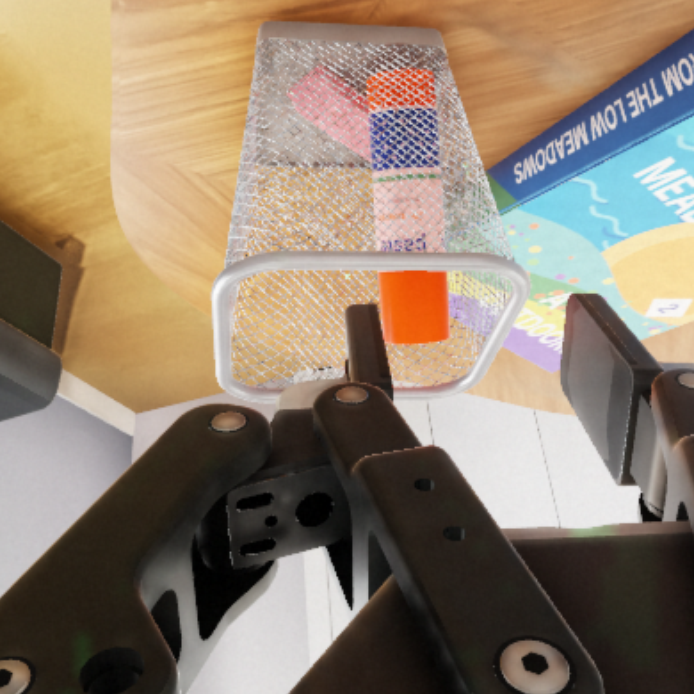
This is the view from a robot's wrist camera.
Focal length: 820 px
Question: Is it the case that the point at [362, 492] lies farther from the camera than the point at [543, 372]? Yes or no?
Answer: no

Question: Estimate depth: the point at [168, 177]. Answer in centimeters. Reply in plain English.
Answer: Around 38.8 centimetres.

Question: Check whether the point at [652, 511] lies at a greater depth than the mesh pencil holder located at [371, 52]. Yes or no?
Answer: no

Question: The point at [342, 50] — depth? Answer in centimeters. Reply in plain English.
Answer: Roughly 31.2 centimetres from the viewpoint.

